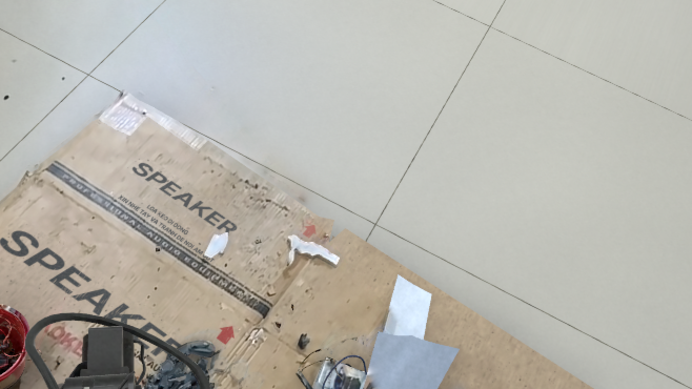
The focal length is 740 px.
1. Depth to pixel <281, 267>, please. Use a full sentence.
From the lens, pixel <281, 267> is about 1.21 metres away.
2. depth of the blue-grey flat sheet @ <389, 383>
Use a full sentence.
The blue-grey flat sheet @ <389, 383> lies at roughly 1.06 metres from the camera.
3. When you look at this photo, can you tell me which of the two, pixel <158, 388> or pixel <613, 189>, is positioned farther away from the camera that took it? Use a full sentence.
Checking pixel <158, 388> against pixel <613, 189>, the farther from the camera turns out to be pixel <613, 189>.
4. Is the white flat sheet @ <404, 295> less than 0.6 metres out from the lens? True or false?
false
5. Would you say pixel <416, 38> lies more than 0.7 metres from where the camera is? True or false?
true
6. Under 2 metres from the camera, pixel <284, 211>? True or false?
true
